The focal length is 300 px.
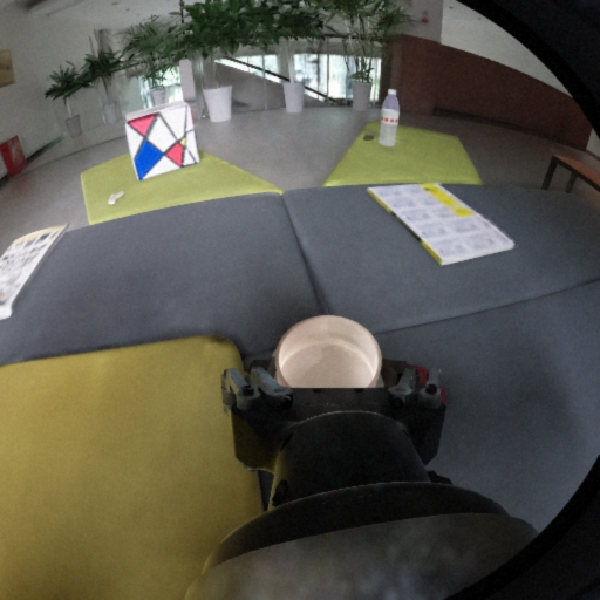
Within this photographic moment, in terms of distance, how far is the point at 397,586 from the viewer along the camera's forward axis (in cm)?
2.0

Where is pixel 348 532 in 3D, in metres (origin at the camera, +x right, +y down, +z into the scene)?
(0.006, 0.029, 0.030)

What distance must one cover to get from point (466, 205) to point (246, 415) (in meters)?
0.75

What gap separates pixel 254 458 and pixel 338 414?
0.04 meters

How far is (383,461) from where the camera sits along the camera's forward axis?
63mm

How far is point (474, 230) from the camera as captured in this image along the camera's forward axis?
0.57 meters

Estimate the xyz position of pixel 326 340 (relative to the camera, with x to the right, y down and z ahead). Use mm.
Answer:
(23, 36, 266)

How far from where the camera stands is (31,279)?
0.50 meters

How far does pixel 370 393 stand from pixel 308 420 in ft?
0.17

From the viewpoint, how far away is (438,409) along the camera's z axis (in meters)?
0.11

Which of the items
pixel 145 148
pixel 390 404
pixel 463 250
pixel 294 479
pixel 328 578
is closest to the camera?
pixel 328 578

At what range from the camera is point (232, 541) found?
38 millimetres

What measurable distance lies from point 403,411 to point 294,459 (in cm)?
5.9

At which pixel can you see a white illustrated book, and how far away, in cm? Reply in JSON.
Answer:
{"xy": [28, 252], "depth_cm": 56.3}

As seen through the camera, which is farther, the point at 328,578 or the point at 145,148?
the point at 145,148

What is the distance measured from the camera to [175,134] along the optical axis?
767 millimetres

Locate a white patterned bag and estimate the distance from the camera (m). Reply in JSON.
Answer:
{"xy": [169, 127], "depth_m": 0.744}

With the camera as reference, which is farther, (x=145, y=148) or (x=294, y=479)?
(x=145, y=148)

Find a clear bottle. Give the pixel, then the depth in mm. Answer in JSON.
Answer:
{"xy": [393, 117], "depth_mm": 897}

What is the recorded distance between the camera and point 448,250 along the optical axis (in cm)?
51.5
